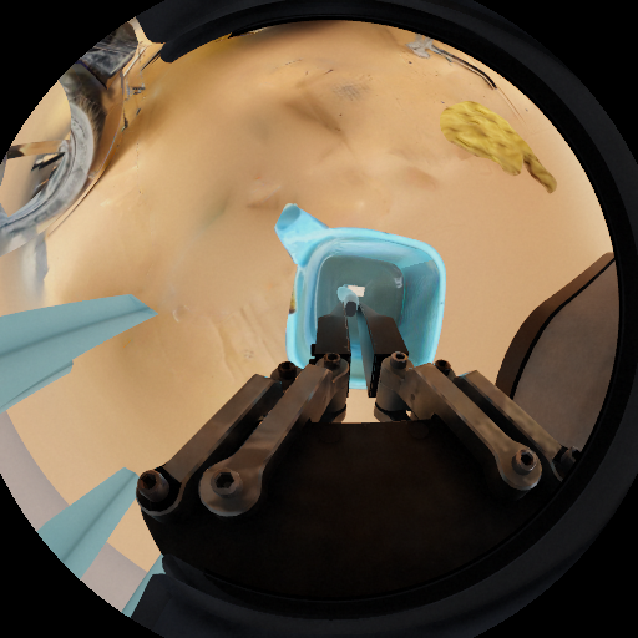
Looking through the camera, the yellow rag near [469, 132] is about 0.270 metres away.
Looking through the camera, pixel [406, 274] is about 0.268 metres away.
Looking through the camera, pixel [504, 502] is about 0.027 metres away.
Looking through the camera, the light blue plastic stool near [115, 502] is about 0.310 metres away.
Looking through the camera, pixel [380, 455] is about 0.042 metres away.
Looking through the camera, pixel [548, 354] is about 0.212 metres away.
